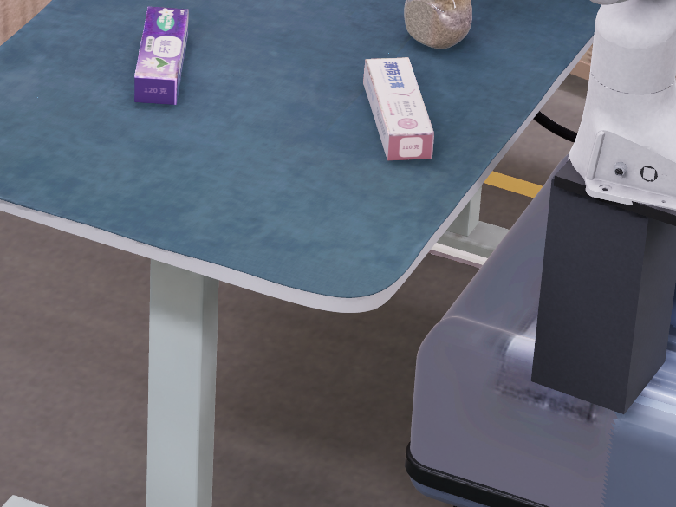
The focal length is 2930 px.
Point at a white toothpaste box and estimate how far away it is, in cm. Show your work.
Position in the image: (399, 92)
Edge pixels: (373, 116), (422, 101)
Apparent span = sqrt((422 - 373)^2 + (116 - 101)^2) = 51 px
Actual span ≈ 7.2 cm
Distance from the camera = focal length * actual span / apparent span = 2930 * 7.2 / 51 = 413.6 cm
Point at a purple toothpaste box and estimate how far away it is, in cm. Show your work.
Position in the image: (159, 81)
Edge pixels: (138, 51), (183, 59)
Apparent span = sqrt((183 - 138)^2 + (59 - 51)^2) = 46 px
Actual span ≈ 6.2 cm
Distance from the camera = focal length * actual span / apparent span = 2930 * 6.2 / 46 = 394.9 cm
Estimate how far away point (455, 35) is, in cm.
405.7
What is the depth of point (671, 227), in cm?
389.8
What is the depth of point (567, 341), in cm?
394.4
